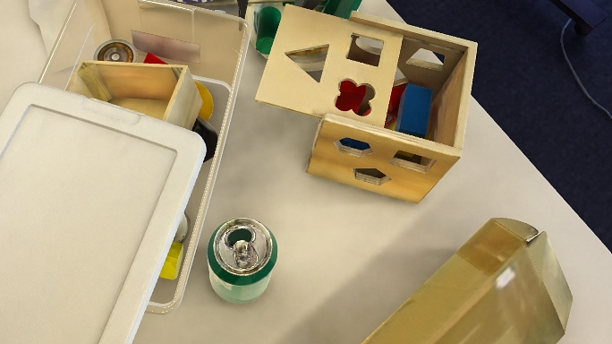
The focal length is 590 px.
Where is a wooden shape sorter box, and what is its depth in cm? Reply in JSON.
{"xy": [307, 30], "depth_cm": 63.1}
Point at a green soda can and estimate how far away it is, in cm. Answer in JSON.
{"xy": [253, 244], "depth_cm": 54.2}
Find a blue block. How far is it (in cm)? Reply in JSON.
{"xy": [412, 108], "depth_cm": 66.4}
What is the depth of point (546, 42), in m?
1.736
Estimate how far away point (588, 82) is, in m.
1.685
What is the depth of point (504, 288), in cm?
55.0
